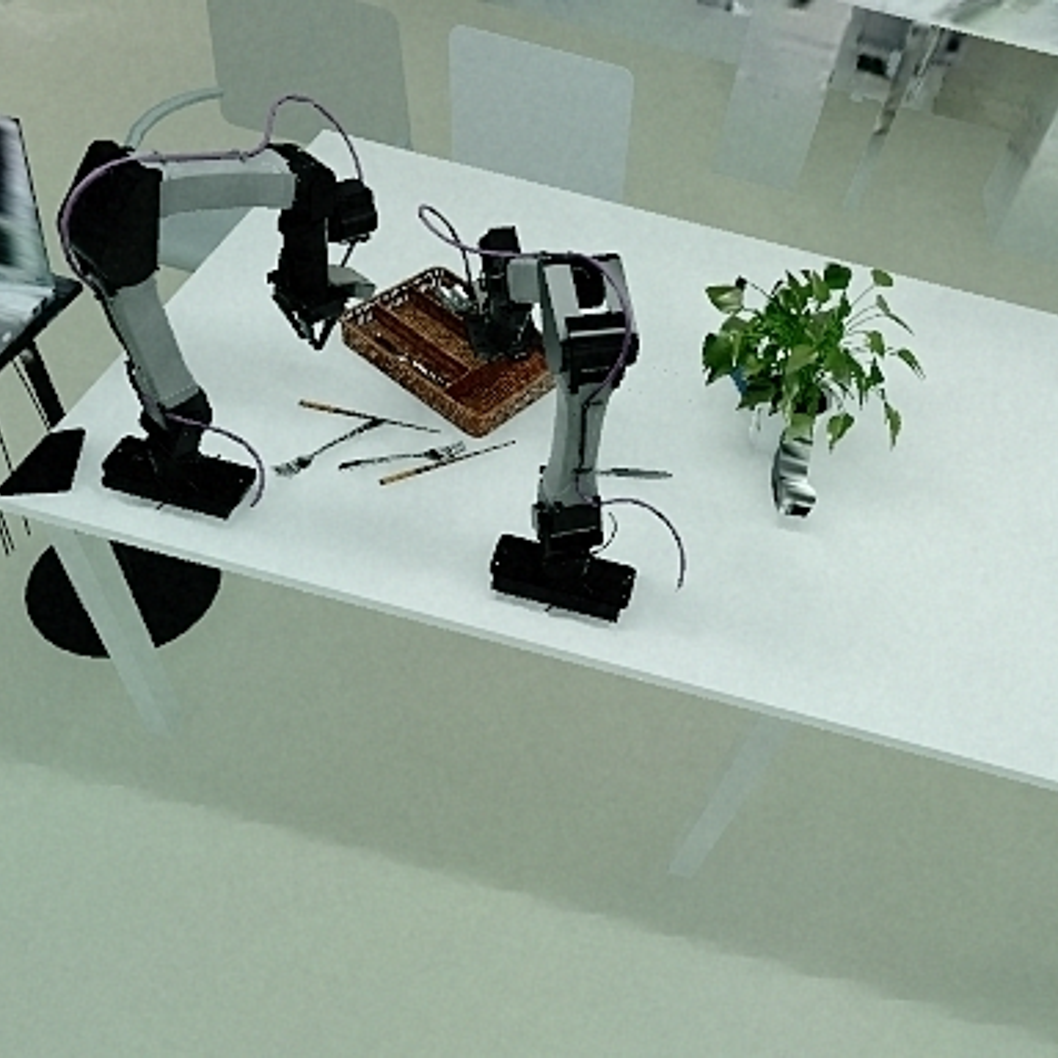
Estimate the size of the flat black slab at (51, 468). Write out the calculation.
Physical size ≈ 12.5 cm
Edges: (27, 495), (85, 432)
Size in pixels = √((85 - 27)² + (495 - 432)²) = 86 px
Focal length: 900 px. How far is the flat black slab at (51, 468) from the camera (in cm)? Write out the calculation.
Depth = focal length × physical size / size in pixels = 900 × 12.5 / 86 = 130.8 cm
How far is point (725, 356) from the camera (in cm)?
136.9
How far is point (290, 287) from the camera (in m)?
1.219
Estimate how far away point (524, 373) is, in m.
1.551
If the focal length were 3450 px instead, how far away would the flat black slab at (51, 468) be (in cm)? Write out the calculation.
Depth = focal length × physical size / size in pixels = 3450 × 12.5 / 86 = 501.5 cm
